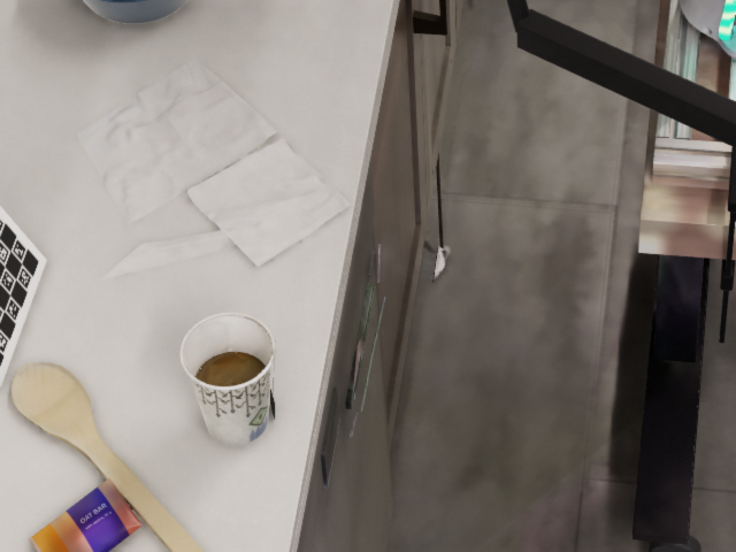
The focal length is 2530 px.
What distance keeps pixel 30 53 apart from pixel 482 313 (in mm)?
1024

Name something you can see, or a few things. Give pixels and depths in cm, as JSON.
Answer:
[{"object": "crumpled paper towel", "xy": [192, 138], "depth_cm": 268.5}, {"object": "wooden utensil", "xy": [55, 413], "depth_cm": 246.4}, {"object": "paper cup", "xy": [243, 386], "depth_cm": 234.1}, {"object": "white paper towel", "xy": [247, 194], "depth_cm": 263.4}]

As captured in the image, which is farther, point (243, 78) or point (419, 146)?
point (419, 146)

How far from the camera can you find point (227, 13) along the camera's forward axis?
2.81 meters

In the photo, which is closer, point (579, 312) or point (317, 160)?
point (317, 160)

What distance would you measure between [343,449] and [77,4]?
0.58 metres

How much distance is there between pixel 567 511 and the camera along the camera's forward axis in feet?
11.11

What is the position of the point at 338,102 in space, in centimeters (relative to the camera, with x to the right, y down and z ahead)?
(-3.1, -18.5, 271.3)

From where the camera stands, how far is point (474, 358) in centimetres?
355.3

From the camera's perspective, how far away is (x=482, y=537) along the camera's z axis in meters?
3.37

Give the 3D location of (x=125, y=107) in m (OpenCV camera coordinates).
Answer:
(-0.260, -0.181, 2.722)

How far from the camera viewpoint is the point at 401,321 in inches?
133.48

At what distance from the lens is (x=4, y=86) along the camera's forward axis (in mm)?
2751

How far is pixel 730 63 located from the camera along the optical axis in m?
2.87

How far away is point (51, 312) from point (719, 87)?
812 millimetres

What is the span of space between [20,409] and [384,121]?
75.6cm

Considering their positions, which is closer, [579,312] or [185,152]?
[185,152]

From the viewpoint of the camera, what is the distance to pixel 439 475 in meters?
3.43
